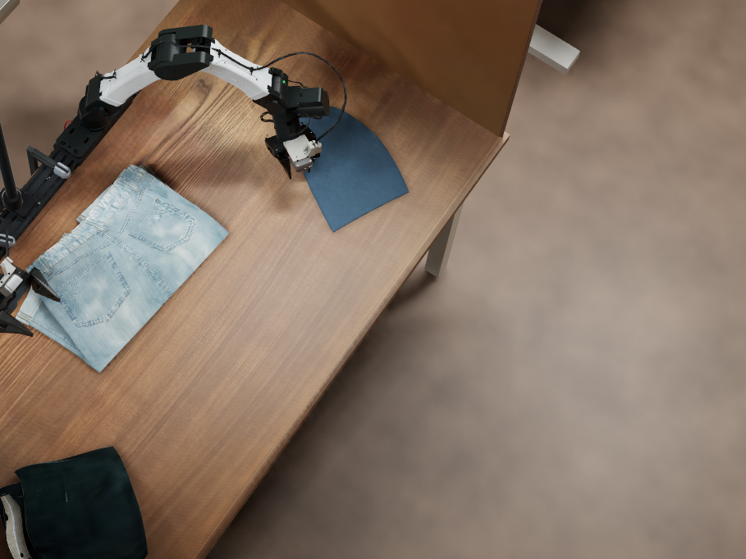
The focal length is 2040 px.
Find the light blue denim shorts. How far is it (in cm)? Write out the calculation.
Position in the image: (130, 277)
Endpoints: (48, 336), (179, 195)
Span in pixels = √((179 − 48)² + (336 − 195)²) = 192 px
Real span ≈ 43.0 cm
Depth = focal length × real span / span in pixels = 2040 × 43.0 / 192 = 456.9 cm
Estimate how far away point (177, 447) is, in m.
4.327
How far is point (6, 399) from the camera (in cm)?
433.5
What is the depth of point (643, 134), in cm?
558.3
